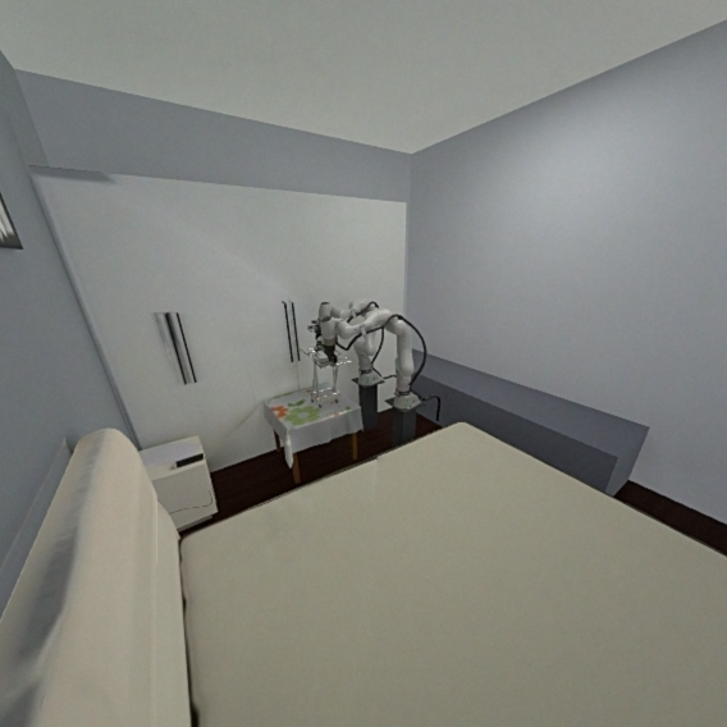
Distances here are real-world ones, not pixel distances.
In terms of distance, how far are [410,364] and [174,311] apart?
163.8 centimetres

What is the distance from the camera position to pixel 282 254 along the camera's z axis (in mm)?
2239

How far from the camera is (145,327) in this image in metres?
1.883

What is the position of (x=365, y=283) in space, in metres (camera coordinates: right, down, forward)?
(0.019, -0.733, 2.715)

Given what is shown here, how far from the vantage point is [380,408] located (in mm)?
3262

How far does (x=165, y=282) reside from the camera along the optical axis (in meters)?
1.885

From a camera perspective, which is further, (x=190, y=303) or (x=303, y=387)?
(x=303, y=387)

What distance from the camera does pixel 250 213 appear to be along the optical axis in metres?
2.054

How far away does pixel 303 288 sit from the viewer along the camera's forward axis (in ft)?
7.883

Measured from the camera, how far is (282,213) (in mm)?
2167

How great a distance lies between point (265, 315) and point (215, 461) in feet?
4.176

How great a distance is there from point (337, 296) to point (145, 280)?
4.455 feet

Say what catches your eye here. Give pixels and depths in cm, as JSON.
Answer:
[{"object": "silver metal folding stool", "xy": [306, 351], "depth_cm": 221.7}, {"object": "white wardrobe", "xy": [161, 266], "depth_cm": 185.6}]

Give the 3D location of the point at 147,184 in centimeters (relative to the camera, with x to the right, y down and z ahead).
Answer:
(-124.2, -102.5, 172.9)

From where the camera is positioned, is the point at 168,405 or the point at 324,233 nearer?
the point at 168,405

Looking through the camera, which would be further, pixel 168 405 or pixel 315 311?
pixel 315 311

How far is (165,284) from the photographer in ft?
6.196

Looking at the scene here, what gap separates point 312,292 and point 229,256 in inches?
26.10
